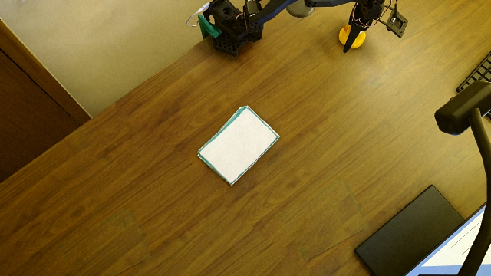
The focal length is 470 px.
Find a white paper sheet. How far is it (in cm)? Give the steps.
Position in the image: (229, 159)
Edges: (213, 170), (262, 120)
Span in the image = √((262 − 213)² + (170 − 120)²) = 70 px
Real span ≈ 15.1 cm
Depth = focal length × real span / span in the image = 470 × 15.1 / 70 = 101.4 cm
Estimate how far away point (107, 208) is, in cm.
96.3
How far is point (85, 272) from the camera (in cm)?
92.7
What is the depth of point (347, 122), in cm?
102.2
